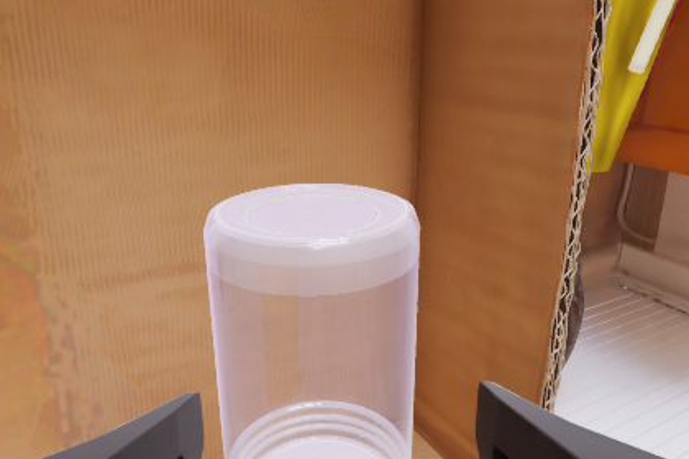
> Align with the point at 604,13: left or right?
right
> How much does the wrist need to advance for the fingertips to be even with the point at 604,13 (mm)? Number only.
23
